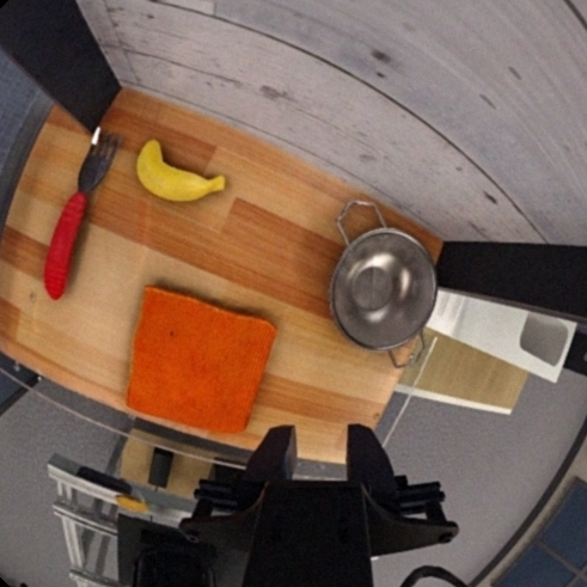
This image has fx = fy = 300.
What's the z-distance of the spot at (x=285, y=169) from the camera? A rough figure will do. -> 22 cm from the camera.
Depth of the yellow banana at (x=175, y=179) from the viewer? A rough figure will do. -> Roughly 18 cm.
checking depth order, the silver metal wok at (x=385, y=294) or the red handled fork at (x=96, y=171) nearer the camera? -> The closer one is the red handled fork.
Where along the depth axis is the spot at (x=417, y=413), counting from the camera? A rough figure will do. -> It's 104 cm away.
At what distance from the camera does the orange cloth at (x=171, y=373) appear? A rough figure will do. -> 21 cm or so.
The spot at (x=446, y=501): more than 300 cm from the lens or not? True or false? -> False.
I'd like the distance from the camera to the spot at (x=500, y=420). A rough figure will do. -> Roughly 121 cm from the viewpoint.
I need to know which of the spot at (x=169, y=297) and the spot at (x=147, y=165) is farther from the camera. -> the spot at (x=169, y=297)
